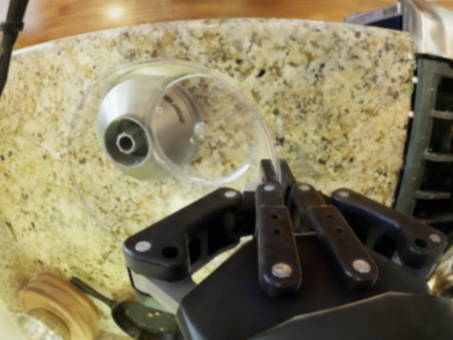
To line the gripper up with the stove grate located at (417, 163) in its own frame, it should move 23 cm to the right and 5 cm down.
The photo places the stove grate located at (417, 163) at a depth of 32 cm.
